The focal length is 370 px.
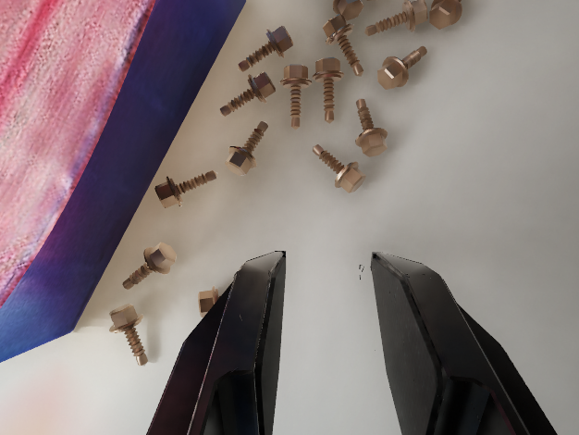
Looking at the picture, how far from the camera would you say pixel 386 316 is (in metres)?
0.086

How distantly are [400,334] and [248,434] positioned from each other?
0.034 meters

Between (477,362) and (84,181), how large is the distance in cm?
9.4

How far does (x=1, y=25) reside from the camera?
0.234 ft

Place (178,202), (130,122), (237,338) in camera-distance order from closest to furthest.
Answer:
(237,338) < (130,122) < (178,202)

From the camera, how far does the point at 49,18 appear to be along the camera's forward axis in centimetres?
7.3

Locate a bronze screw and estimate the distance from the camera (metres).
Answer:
(353, 181), 0.120 metres

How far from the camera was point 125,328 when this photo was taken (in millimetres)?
116

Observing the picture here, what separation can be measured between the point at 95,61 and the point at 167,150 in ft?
0.191

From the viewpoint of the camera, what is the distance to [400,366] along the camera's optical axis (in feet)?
0.241

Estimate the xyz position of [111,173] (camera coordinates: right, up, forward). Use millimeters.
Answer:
(-50, 12, 103)

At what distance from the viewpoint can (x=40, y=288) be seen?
9.6 cm

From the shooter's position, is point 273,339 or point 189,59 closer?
point 273,339

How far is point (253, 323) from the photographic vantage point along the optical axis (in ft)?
0.204

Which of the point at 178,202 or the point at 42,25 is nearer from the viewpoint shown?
the point at 42,25

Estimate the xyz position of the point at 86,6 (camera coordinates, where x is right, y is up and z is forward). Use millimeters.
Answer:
(-40, 42, 73)

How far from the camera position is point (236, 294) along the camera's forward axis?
6.9cm

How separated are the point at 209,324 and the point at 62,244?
0.053 meters
